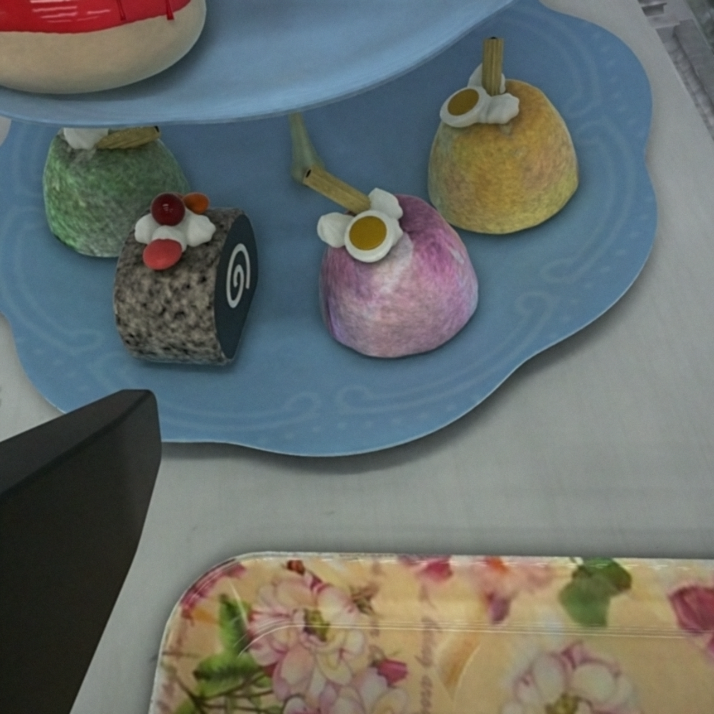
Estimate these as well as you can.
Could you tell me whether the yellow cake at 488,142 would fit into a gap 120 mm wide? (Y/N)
Y

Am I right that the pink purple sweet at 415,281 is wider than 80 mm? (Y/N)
N

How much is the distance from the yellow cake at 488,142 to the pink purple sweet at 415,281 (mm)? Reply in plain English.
~60 mm

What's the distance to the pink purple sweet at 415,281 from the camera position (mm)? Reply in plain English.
Roughly 256 mm from the viewpoint.

